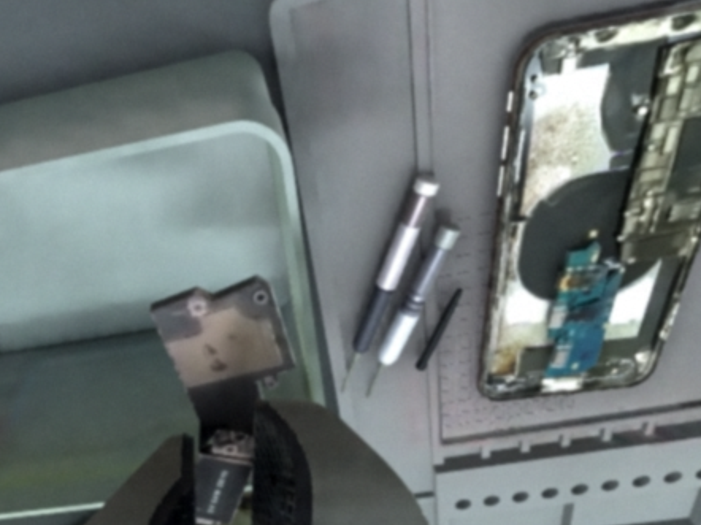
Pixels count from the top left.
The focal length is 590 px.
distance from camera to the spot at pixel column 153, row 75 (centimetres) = 18
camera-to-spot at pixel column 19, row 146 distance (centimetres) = 13
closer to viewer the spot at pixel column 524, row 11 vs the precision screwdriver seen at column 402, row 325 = spot at pixel column 524, row 11
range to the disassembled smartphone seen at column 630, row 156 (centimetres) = 23
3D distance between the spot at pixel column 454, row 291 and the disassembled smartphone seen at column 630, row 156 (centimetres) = 7
